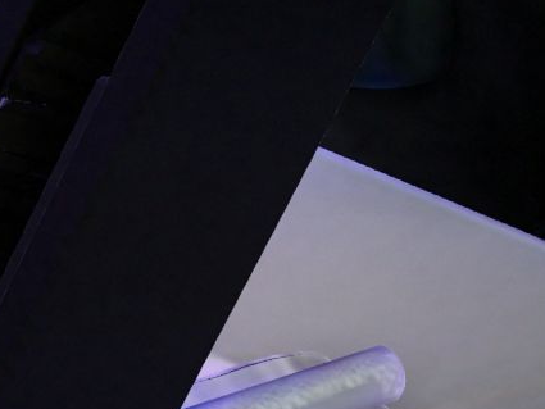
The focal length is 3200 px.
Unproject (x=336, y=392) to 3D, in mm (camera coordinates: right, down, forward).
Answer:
(9, 26, 442)

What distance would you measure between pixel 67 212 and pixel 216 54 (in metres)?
0.026

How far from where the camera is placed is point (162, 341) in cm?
39.9

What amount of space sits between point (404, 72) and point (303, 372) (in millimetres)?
132

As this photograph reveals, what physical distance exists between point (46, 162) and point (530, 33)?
176mm

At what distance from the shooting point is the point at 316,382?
1.447 ft

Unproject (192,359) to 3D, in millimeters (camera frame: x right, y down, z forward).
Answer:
(-10, 20, 403)

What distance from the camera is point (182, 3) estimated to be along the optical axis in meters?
0.378

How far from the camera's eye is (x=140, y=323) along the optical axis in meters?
0.395

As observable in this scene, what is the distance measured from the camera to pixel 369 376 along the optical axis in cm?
44.5

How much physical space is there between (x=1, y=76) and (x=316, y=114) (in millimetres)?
40

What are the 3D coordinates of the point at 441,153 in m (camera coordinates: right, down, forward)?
(0.030, -0.009, 0.574)

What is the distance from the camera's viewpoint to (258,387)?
1.440 feet

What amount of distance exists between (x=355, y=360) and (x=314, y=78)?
6.5 centimetres

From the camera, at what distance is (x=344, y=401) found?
1.452ft

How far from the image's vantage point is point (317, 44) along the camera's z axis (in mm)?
390

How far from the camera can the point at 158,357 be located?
1.310 ft
